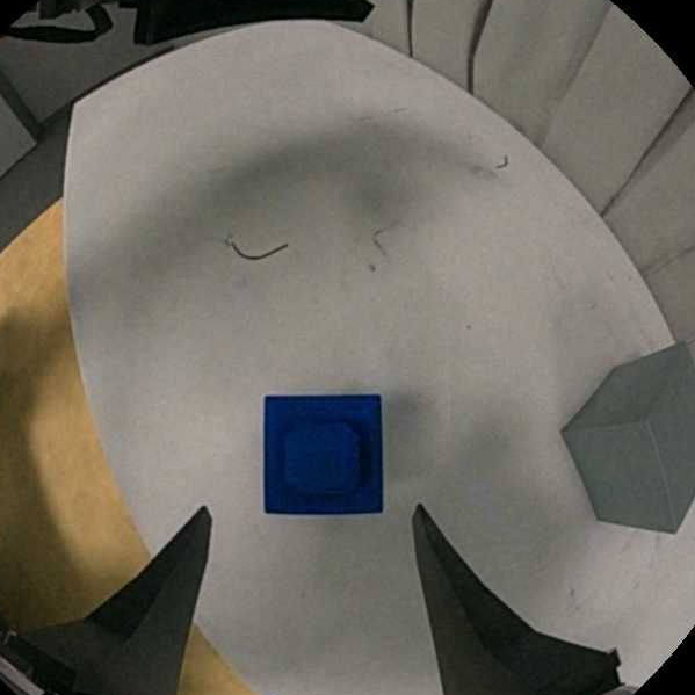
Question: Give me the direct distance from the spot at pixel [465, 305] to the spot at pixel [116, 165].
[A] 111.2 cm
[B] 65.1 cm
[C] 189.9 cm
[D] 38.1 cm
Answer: [D]

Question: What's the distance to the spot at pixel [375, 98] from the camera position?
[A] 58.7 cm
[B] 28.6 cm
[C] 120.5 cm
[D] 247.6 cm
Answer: [B]

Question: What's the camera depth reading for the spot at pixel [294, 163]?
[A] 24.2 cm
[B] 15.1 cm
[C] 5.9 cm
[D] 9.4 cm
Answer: [A]

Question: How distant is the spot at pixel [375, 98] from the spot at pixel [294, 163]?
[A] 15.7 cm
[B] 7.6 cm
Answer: [A]

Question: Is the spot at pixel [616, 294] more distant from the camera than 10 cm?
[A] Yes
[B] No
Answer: [A]

